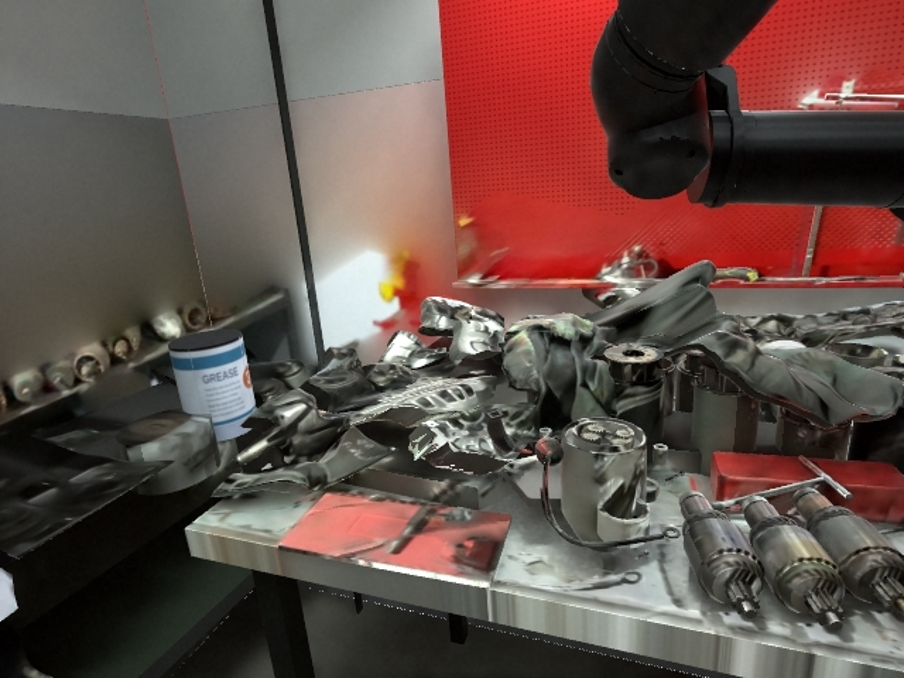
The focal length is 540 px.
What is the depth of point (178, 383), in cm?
101.2
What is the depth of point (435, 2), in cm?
111.8
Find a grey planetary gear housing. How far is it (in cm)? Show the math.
Location: (613, 473)
Edge pixels: (563, 428), (608, 552)
Apparent size = √((608 - 563)² + (552 - 428)²) = 132 px
Physical size ≈ 13.6 cm
Depth = focal length · physical size / apparent size = 540 · 13.6 / 132 = 55.6 cm
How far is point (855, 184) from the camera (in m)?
0.428
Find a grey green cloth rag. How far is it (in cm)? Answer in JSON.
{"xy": [671, 318], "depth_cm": 74.4}
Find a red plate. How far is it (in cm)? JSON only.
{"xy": [400, 531], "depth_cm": 62.1}
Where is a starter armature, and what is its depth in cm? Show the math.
Location: (728, 569)
Edge pixels: (693, 571), (747, 538)
Apparent size = √((747 - 693)² + (571 - 538)²) = 63 px
Physical size ≈ 5.9 cm
Depth = focal length · physical size / apparent size = 540 · 5.9 / 63 = 50.6 cm
